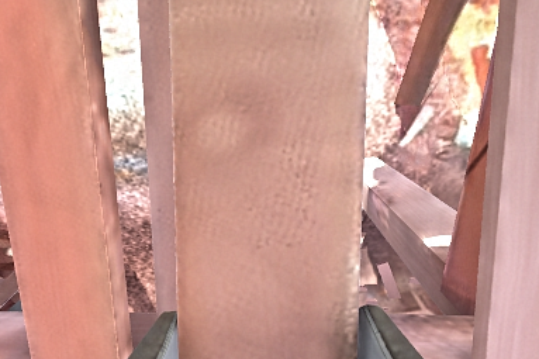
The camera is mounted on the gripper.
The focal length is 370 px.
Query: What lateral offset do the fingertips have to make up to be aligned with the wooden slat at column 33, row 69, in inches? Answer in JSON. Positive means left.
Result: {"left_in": 3.2}
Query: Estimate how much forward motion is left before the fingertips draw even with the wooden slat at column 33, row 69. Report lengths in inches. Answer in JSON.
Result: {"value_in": 2.6}
